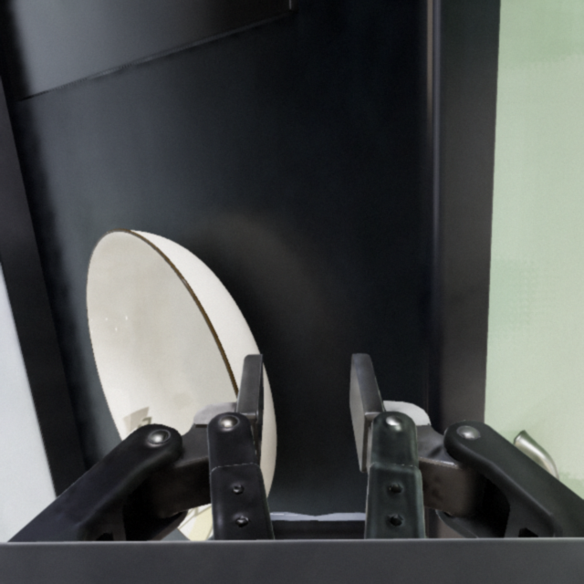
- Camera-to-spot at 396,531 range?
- 4.2 in or so.
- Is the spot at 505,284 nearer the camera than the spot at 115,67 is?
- Yes
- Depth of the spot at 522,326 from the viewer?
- Somewhere near 10.8 in.
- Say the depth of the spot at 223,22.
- I'd estimate 9.6 in.
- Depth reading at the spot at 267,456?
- 10.5 in.
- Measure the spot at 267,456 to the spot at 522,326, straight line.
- Somewhere around 5.6 in.
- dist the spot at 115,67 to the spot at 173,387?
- They're about 8.4 in apart.
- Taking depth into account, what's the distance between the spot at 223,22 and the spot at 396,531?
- Estimated: 8.7 in.
